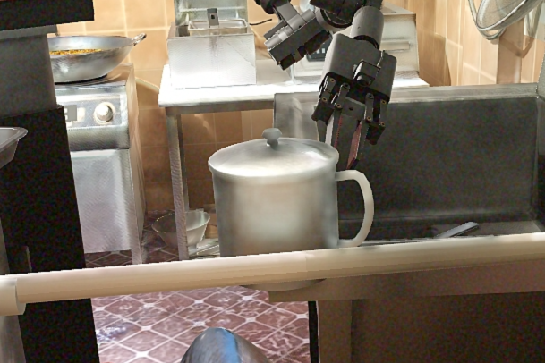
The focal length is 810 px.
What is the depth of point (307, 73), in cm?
245.0
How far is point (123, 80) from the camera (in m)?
2.588
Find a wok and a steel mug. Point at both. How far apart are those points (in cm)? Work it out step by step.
Wok: pixel (98, 62), depth ≈ 251.4 cm
Steel mug: pixel (292, 206), depth ≈ 73.3 cm
Offset across the image ≈ 79.7 cm
Depth offset = 251.4 - 73.3 = 178.1 cm
Straight-line distance = sqrt(offset across the image^2 + depth offset^2) = sqrt(79.7^2 + 178.1^2) = 195.1 cm
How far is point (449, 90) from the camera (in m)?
1.490
